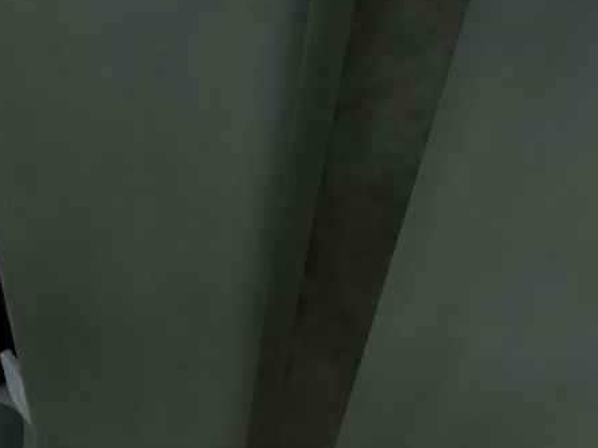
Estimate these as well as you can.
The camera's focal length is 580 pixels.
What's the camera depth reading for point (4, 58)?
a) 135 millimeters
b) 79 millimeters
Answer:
b
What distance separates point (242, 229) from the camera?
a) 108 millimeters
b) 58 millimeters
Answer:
a
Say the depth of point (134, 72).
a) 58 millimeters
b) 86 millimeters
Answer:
b
